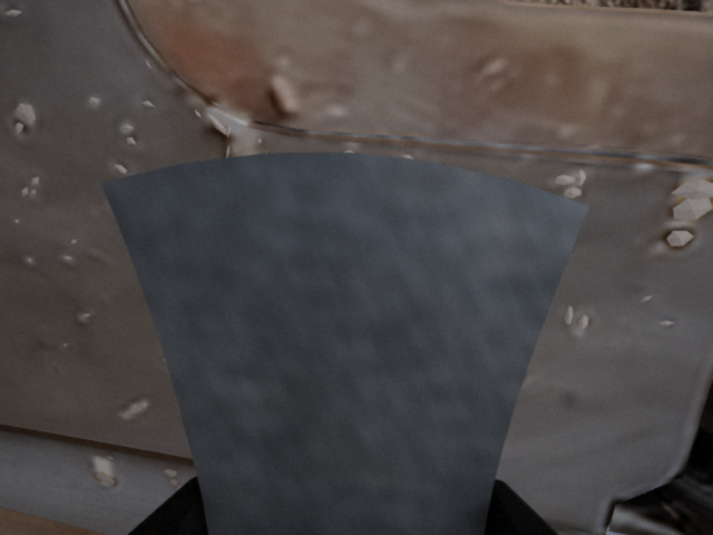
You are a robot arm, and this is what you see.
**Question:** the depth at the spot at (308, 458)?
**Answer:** 97 mm

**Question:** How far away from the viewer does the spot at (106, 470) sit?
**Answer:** 225 mm

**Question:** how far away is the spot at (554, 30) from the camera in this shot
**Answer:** 129 mm

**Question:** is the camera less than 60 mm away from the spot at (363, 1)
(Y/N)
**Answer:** N

